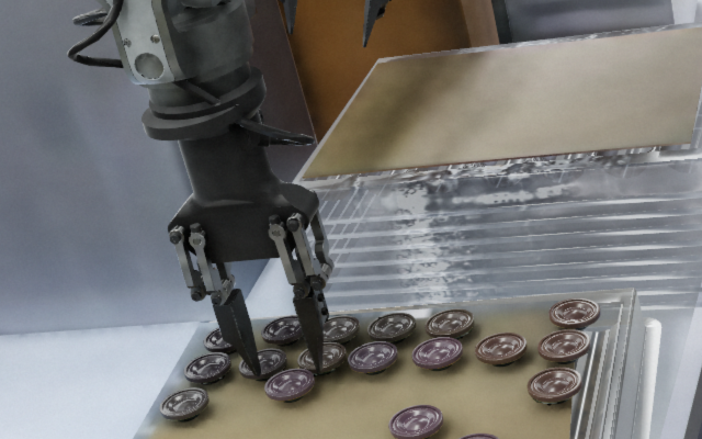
How far back from the lens is the brown sheet at 529,123?
Options: 18.2 inches | 28.0 inches | 43.3 inches
Answer: 43.3 inches
Need depth of pixel 109,257 from the camera.
Options: 67.8 inches | 46.4 inches | 31.8 inches
Answer: 46.4 inches
please estimate depth for pixel 627,71
Options: 84.6 inches | 45.1 inches
Answer: 45.1 inches
Give me the depth of pixel 207,165.
Options: 34.8 inches | 10.9 inches | 19.4 inches
Answer: 34.8 inches
Estimate depth: pixel 325,348.
Options: 39.5 inches | 61.7 inches
Answer: 39.5 inches
Which has the larger distance to the camera, pixel 297,291 or pixel 557,111?
Options: pixel 297,291 | pixel 557,111
Answer: pixel 557,111
Give me the direct distance from the brown sheet at 529,123 to pixel 557,111. Use inches.
Answer: 1.0 inches
Depth to pixel 8,64, please.
Options: 15.2 inches | 44.7 inches | 31.2 inches | 21.8 inches
Answer: 44.7 inches
